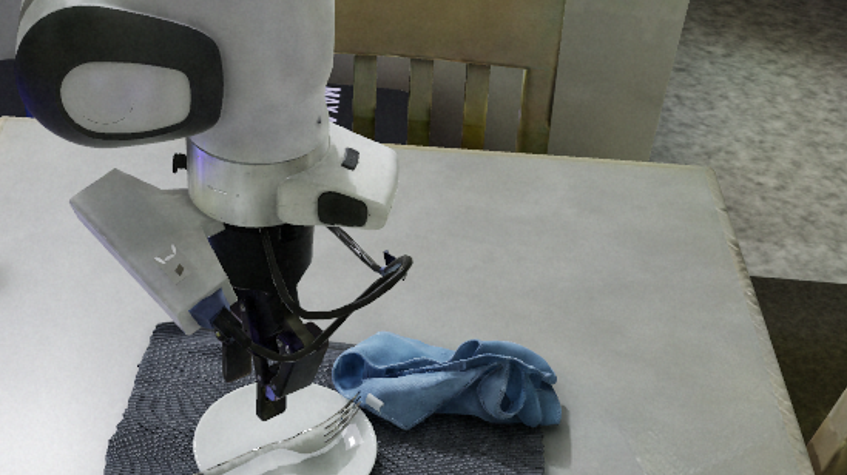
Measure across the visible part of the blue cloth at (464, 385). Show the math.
Actual size ≈ 18.2 cm
Opposite edges: (331, 375), (556, 393)
Size in the image = √((556 - 331)² + (393 - 375)²) = 226 px
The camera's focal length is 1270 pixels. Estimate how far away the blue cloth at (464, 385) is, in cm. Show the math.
Distance = focal length · actual size / size in the image = 1270 · 18.2 / 226 = 102.3 cm
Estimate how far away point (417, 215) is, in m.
1.232
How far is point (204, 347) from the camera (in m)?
1.061
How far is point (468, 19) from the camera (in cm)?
135.6
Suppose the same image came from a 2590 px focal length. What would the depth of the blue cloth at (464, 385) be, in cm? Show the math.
Distance = focal length · actual size / size in the image = 2590 · 18.2 / 226 = 208.6 cm
